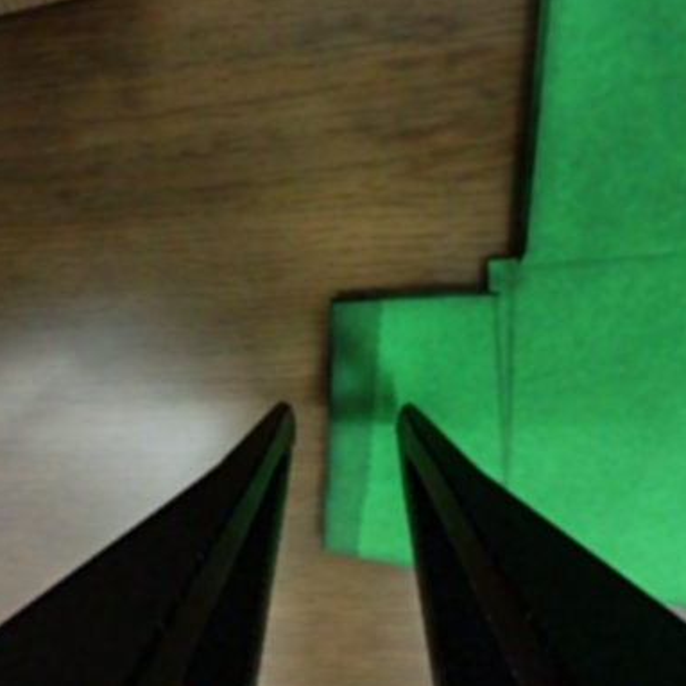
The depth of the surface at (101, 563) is 4 centimeters.
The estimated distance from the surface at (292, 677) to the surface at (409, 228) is 21 centimeters.
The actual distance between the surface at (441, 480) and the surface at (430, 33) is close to 11 centimeters.
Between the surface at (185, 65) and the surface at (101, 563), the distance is 11 centimeters.
